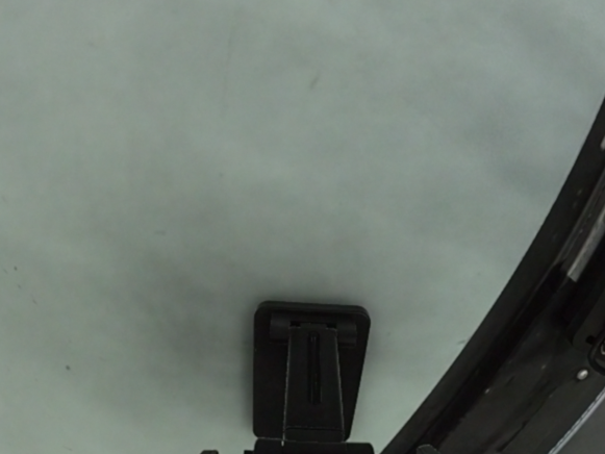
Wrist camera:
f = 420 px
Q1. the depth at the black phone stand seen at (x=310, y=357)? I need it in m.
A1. Somewhere near 0.214 m.

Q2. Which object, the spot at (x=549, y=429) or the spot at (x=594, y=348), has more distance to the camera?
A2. The spot at (x=549, y=429) is the farther one.

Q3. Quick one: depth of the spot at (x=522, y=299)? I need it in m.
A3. It's about 0.274 m away.

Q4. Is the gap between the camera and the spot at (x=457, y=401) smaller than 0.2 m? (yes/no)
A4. No.

